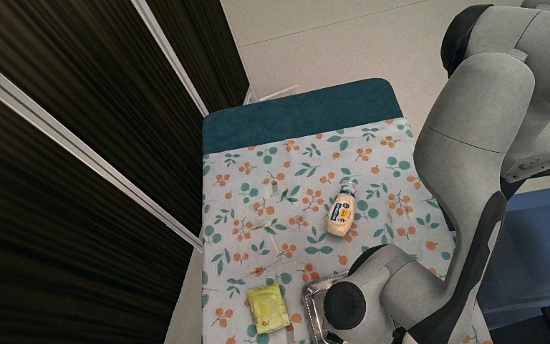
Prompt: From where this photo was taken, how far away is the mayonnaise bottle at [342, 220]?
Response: The mayonnaise bottle at [342, 220] sits about 96.7 cm away.

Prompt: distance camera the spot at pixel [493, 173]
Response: Depth: 44.4 cm.

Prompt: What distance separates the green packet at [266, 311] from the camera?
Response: I'd say 91.3 cm.

